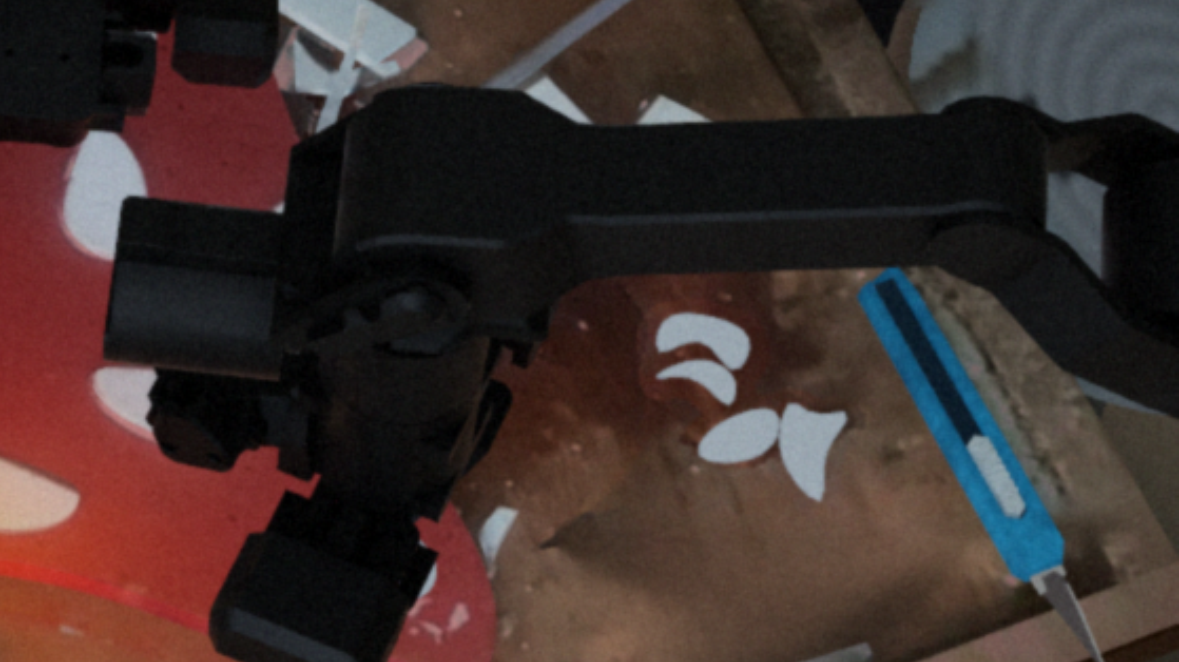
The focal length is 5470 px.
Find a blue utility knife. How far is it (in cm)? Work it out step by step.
Position in the image: (1007, 523)
Edges: (963, 488), (1016, 458)
Size in pixels = sqrt((1016 - 963)^2 + (488 - 458)^2) = 61 px
Real size ≈ 2.3 cm
Depth = focal length * real size / size in pixels = 5470 * 2.3 / 61 = 206.2 cm
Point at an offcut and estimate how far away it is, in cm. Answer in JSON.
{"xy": [804, 441], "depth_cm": 208.5}
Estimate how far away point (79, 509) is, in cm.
203.4
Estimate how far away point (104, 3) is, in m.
2.00
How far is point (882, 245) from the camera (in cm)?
176.1
